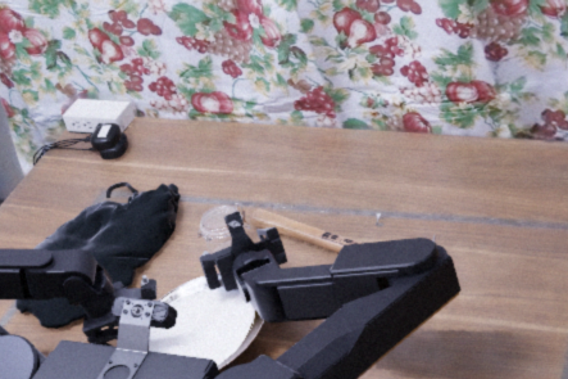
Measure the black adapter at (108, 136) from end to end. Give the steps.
Physical span ≈ 6.2 cm
Edges: (91, 136), (120, 136)
Span in the image = 120 - 91 = 29 px
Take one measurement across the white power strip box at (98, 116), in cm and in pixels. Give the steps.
Physical span ≈ 15.8 cm
Edges: (62, 116), (134, 116)
Span in the image = 134 - 62 = 72 px
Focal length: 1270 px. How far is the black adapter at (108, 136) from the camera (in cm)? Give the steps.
Distance = focal length · physical span / span in the image = 1270 · 6.2 / 29 = 271.5 cm
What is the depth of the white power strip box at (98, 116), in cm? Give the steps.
Distance = focal length · physical span / span in the image = 1270 · 15.8 / 72 = 278.7 cm
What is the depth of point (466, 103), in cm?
248.9
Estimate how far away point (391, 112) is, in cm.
259.0
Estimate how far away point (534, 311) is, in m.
2.112
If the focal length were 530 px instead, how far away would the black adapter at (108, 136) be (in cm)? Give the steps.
Distance = focal length · physical span / span in the image = 530 · 6.2 / 29 = 113.3 cm
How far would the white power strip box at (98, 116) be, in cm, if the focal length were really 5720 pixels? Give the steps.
Distance = focal length · physical span / span in the image = 5720 · 15.8 / 72 = 1255.2 cm
